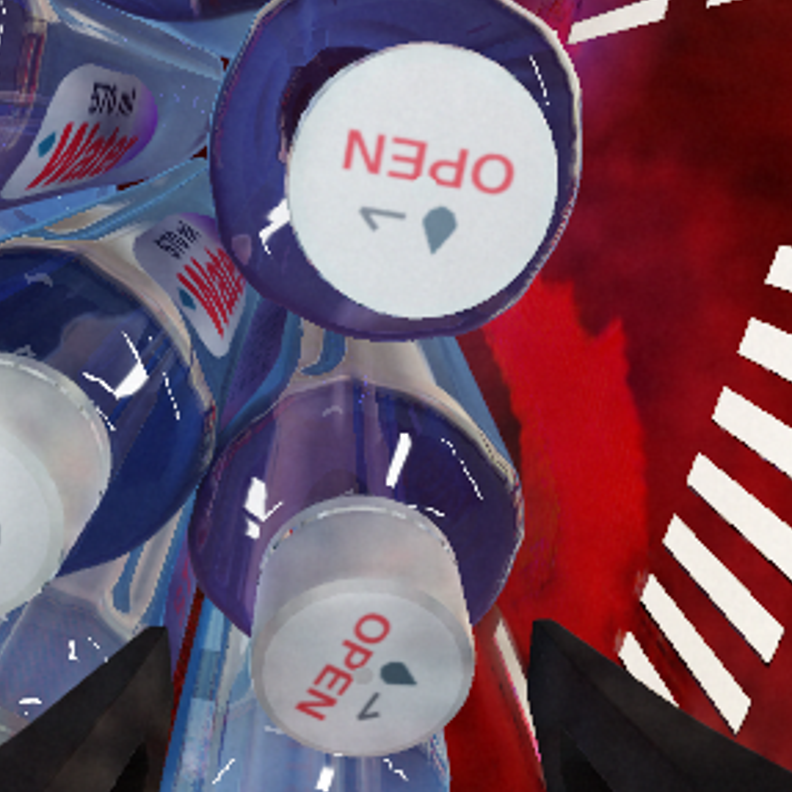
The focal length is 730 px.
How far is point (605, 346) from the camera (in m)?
0.179
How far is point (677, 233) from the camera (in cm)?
15.9
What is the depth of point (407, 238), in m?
0.084
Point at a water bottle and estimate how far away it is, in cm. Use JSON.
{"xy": [351, 177], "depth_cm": 8.2}
